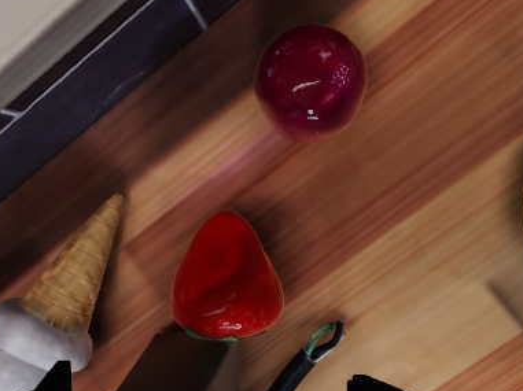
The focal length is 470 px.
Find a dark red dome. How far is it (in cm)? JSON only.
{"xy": [320, 72], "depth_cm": 14.4}
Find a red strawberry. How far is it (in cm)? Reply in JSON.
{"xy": [239, 284], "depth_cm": 15.2}
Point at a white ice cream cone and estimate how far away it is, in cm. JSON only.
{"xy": [56, 329], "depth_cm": 16.7}
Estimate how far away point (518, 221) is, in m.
0.174
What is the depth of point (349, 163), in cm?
18.2
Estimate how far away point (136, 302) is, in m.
0.195
